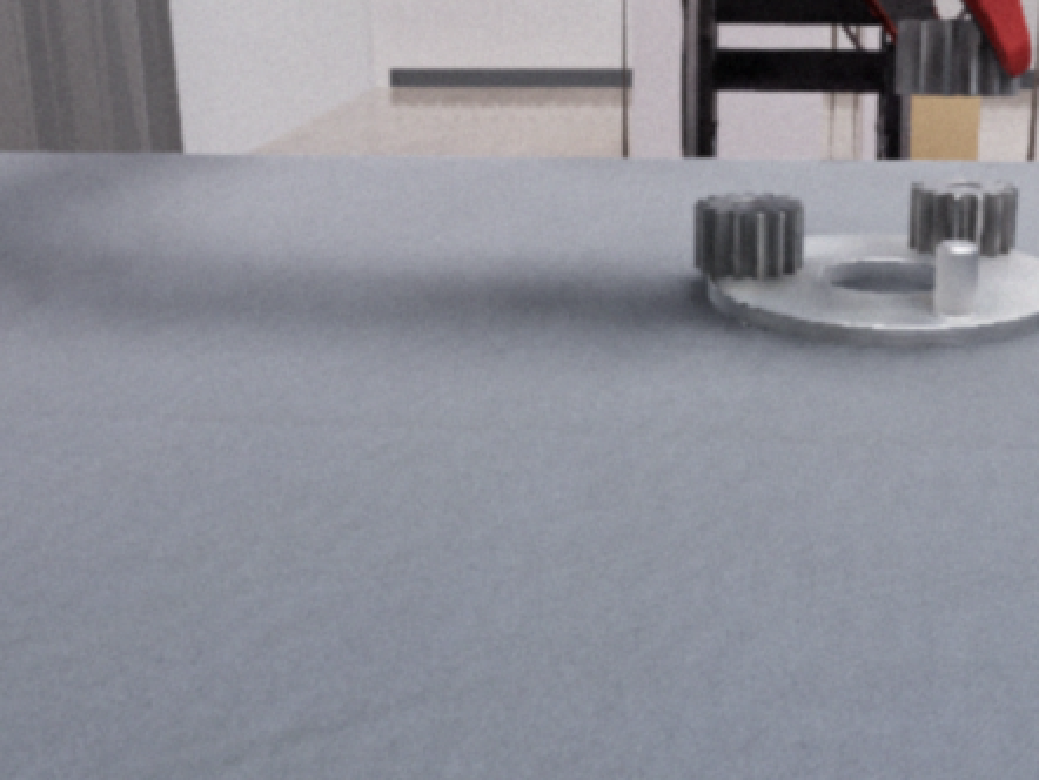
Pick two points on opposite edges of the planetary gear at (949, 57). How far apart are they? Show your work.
Actual size: about 3.4 cm
Edges: (895, 57), (993, 57)
Size in the image = 993 - 895 = 98 px
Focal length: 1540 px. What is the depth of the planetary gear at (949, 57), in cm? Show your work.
Depth = focal length * actual size / size in the image = 1540 * 3.4 / 98 = 53.4 cm
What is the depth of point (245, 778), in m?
0.288
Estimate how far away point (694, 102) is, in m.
1.147
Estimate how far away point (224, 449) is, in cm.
45.0
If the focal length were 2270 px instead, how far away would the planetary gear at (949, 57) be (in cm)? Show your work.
Depth = focal length * actual size / size in the image = 2270 * 3.4 / 98 = 78.8 cm
